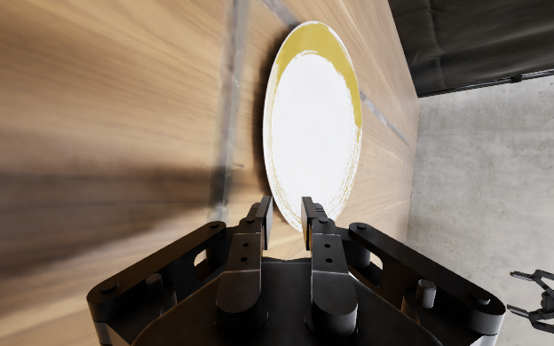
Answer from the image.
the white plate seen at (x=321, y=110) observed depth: 11.6 inches.
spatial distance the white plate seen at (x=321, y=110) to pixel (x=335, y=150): 2.9 inches.
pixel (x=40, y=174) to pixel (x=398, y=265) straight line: 6.3 inches.
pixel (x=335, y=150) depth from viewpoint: 13.4 inches.
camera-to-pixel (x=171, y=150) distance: 5.6 inches.
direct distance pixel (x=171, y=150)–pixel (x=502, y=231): 54.2 inches.
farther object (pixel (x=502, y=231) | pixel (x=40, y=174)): Pixel (x=502, y=231).
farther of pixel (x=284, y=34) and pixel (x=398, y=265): Pixel (x=284, y=34).
